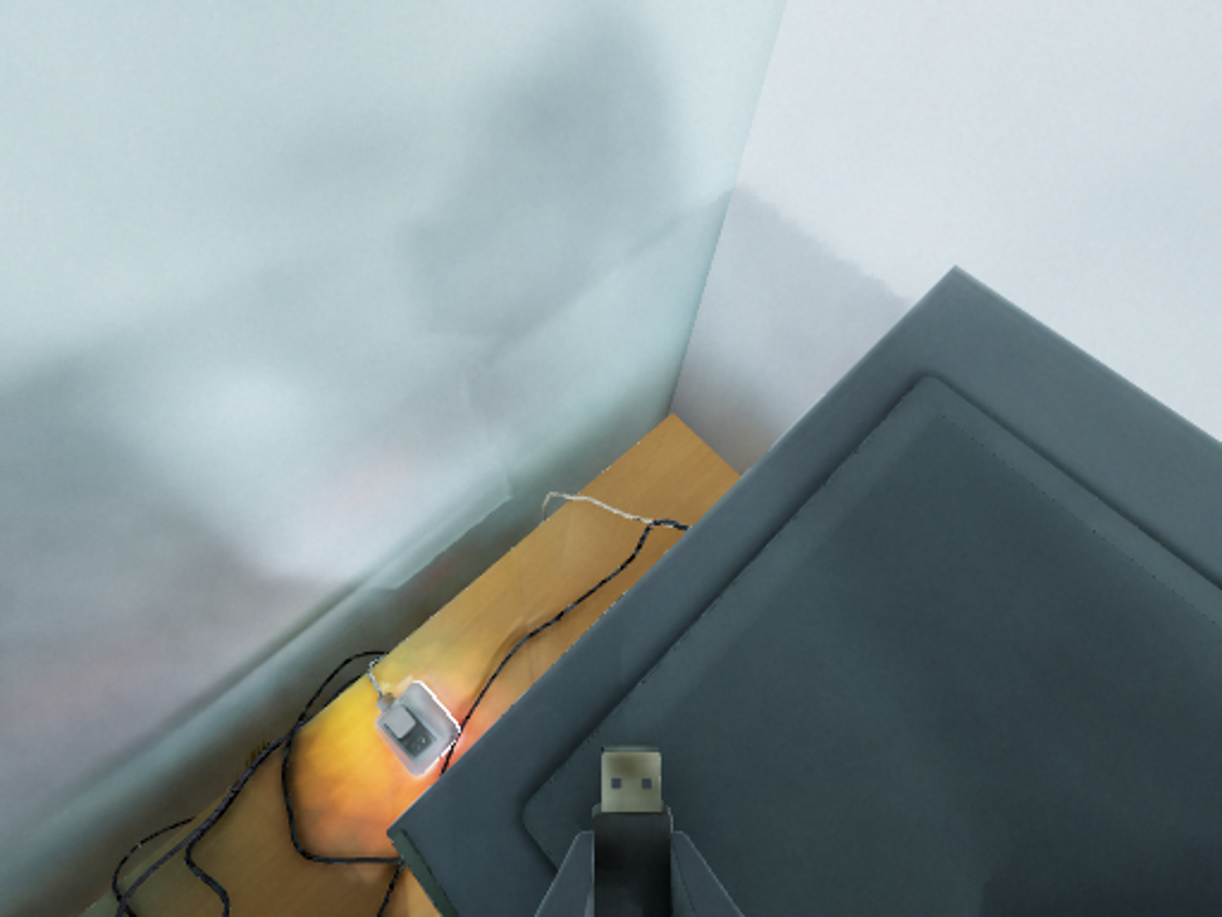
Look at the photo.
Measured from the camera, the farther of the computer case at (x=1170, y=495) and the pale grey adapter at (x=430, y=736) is the pale grey adapter.
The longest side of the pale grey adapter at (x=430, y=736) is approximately 7.3 cm.
